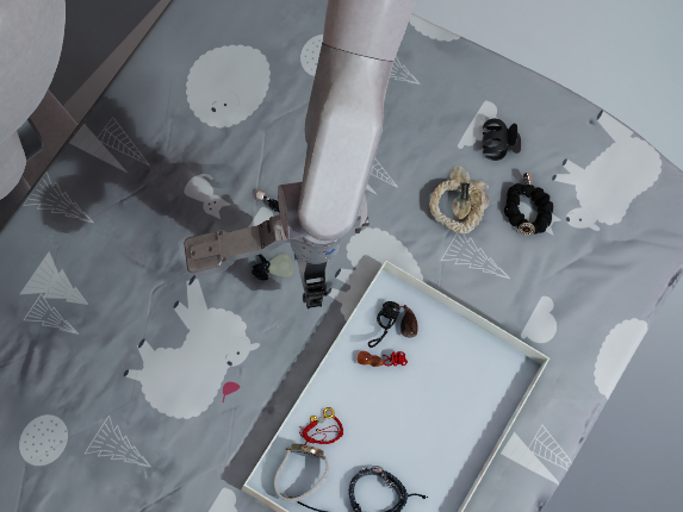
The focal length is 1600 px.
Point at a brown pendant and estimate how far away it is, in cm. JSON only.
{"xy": [389, 311], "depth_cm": 198.6}
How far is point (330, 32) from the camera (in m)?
1.634
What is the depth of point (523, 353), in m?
2.008
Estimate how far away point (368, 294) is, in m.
2.009
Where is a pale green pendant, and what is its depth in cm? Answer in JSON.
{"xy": [277, 264], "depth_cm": 200.0}
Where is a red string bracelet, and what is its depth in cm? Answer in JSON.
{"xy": [329, 413], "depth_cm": 195.0}
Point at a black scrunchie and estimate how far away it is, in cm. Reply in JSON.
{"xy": [529, 192], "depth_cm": 206.6}
